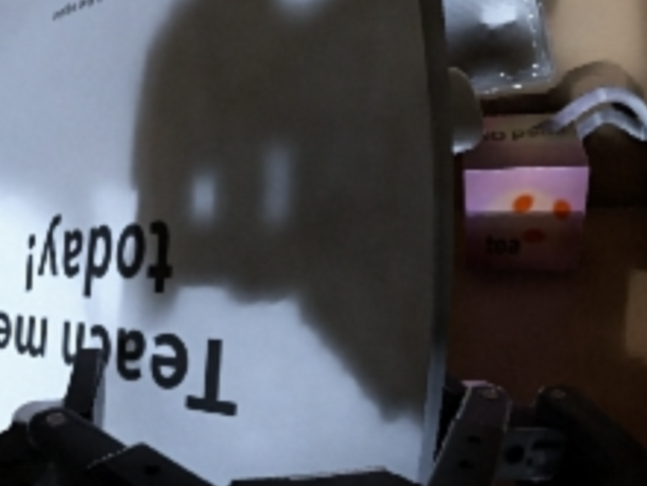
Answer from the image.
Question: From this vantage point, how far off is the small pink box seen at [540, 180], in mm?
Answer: 246

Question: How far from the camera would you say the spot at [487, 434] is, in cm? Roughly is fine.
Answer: 10

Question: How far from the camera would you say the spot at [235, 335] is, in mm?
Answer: 143

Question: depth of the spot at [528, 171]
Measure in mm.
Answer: 245

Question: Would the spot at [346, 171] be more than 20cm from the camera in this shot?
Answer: no

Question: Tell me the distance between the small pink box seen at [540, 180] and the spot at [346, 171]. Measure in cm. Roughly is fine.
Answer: 14

